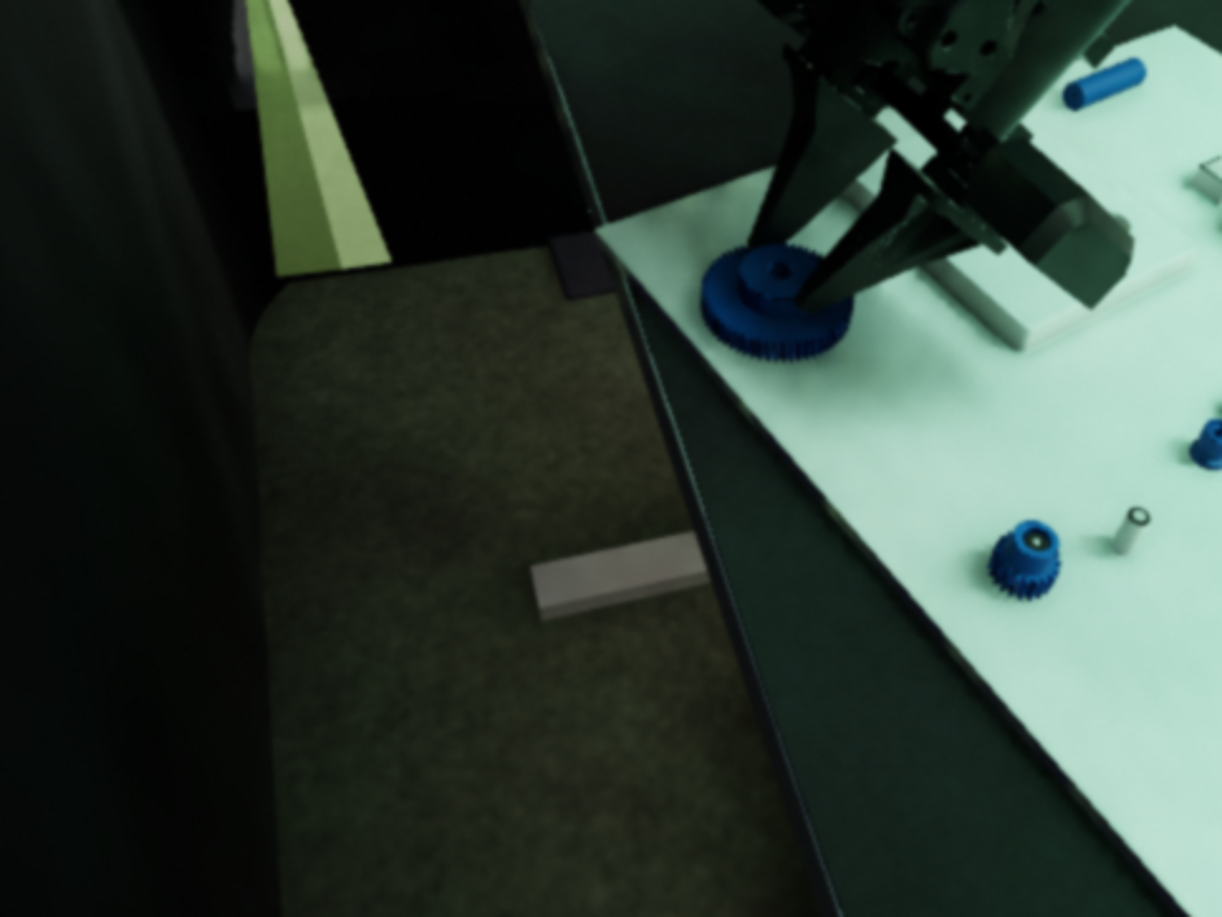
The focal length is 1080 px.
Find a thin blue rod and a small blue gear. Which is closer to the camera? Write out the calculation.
Thin blue rod: pixel (1091, 94), depth: about 55.4 cm
Small blue gear: pixel (1021, 577), depth: about 35.4 cm
Comparison: 35.4 < 55.4
Closer: small blue gear
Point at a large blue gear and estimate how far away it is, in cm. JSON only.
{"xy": [768, 324], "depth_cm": 42.2}
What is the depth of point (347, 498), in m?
1.416
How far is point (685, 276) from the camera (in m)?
0.453
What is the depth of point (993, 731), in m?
0.336
